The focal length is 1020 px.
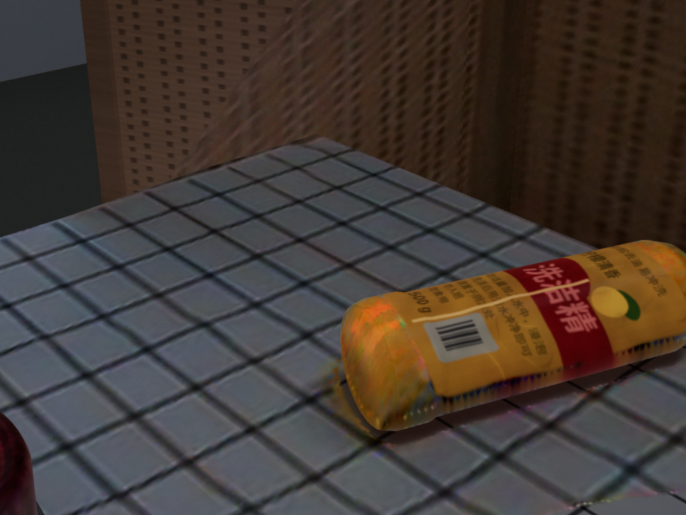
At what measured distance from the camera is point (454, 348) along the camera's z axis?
48.7cm

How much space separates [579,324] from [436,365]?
83 mm

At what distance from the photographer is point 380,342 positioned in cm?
48.0

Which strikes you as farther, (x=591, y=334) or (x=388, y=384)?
(x=591, y=334)

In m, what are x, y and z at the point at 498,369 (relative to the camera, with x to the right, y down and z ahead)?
(0.075, 0.054, 0.498)

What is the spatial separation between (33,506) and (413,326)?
0.281m

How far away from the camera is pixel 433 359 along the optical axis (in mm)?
481

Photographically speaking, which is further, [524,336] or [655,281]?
[655,281]

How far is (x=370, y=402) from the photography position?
50.3cm

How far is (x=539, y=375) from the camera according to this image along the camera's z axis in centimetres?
51.3

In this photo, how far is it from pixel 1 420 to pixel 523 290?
0.330 metres

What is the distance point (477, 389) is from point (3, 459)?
31.2 cm

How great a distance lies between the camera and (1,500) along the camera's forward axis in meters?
0.208

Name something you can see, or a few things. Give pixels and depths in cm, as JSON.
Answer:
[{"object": "yellow cylindrical container", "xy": [635, 298], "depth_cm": 52.8}]

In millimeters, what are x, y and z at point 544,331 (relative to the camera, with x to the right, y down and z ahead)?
(99, 36, 506)

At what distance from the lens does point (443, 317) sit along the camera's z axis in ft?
1.613

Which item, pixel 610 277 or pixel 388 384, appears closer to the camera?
pixel 388 384

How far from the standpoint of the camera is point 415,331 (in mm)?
482
